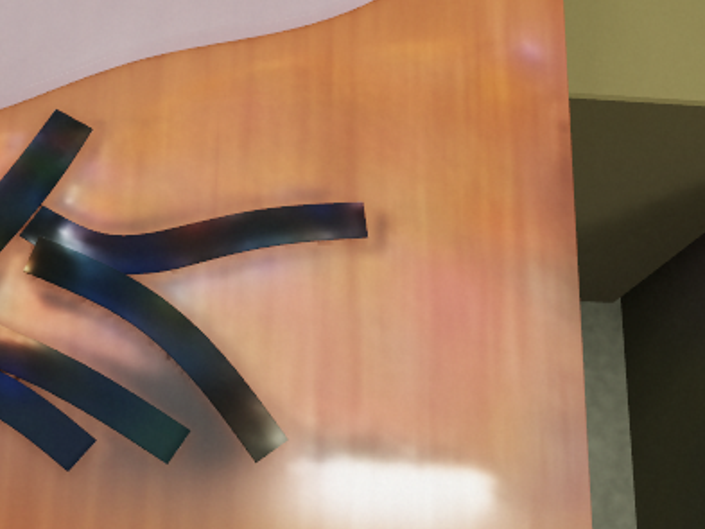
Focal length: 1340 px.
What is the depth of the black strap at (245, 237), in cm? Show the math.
Real size ~ 17.2 cm
Endpoints: (26, 241), (367, 236)
Size in pixels = sqrt((367 - 26)**2 + (241 - 236)**2) = 341 px
Distance from the camera = focal length * real size / size in pixels = 1340 * 17.2 / 341 = 67.6 cm
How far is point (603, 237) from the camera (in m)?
1.296
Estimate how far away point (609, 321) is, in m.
1.523
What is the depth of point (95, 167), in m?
0.691
